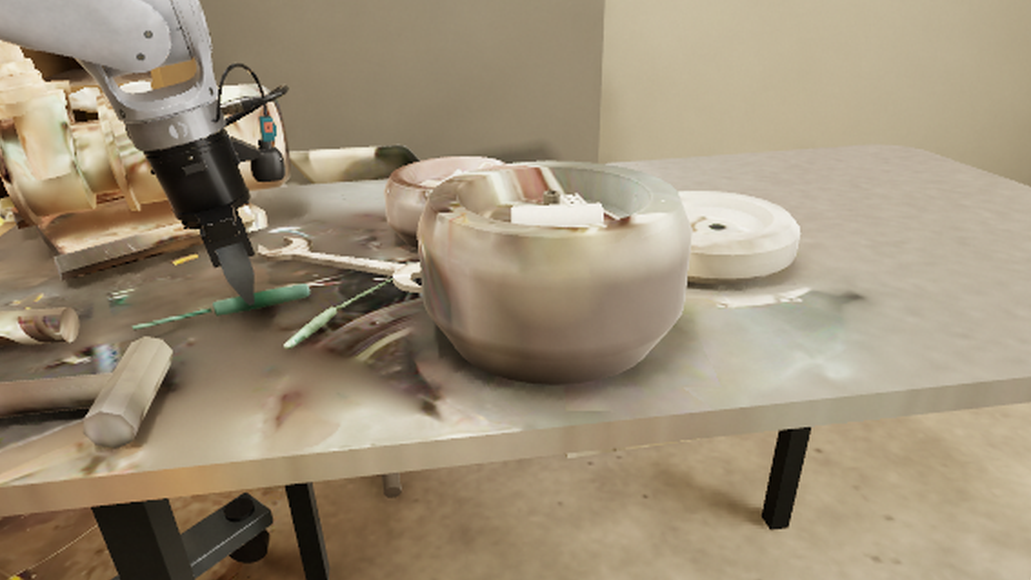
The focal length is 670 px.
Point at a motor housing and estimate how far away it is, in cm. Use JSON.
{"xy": [488, 259], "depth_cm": 46.8}
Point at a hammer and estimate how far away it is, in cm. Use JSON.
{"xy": [117, 420], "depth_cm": 46.1}
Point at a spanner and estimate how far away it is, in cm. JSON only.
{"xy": [293, 250], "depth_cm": 77.5}
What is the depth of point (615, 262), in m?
0.458
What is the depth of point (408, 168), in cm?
81.9
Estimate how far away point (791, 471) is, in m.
1.321
